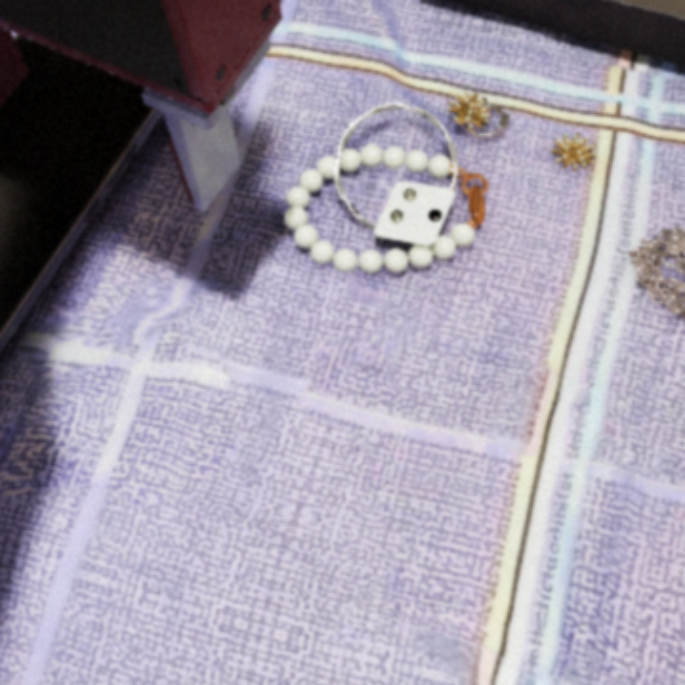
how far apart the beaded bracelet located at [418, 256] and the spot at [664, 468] about 11.9 cm
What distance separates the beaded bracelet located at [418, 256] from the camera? about 53.3 cm
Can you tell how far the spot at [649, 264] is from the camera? about 53.3 cm
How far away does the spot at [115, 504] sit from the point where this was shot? about 49.2 cm
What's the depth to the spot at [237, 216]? about 55.3 cm
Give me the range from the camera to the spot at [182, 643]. about 47.1 cm
